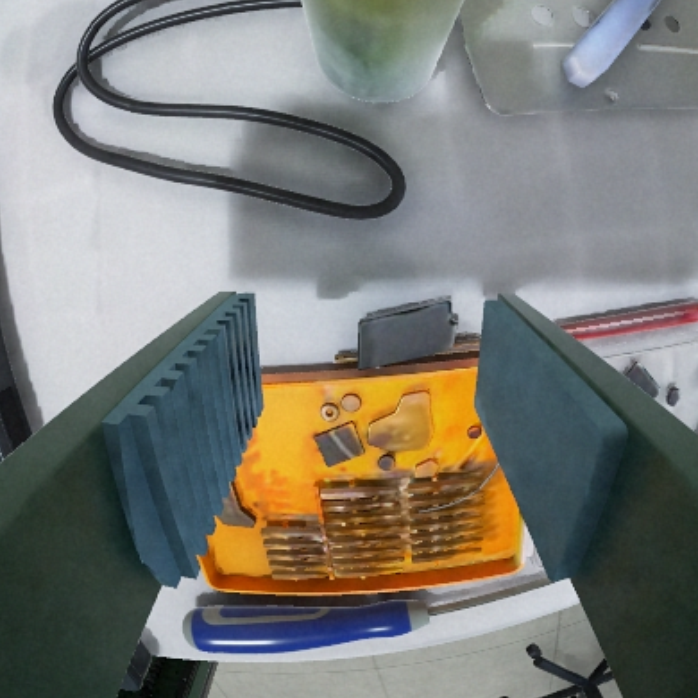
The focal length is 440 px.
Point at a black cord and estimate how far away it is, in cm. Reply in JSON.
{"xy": [138, 165], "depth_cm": 11.7}
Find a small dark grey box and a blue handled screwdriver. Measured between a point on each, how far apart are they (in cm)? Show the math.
Small dark grey box: at (398, 331), depth ≈ 12.9 cm
Blue handled screwdriver: at (222, 636), depth ≈ 12.6 cm
Difference in the image plane ≈ 14.3 cm
Depth difference = 12.9 - 12.6 = 0.3 cm
Distance = √(difference in the image plane² + depth difference²) = √(14.3² + 0.3²) = 14.3 cm
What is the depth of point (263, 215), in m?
0.131
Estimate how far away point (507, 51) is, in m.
0.125
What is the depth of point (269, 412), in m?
0.135
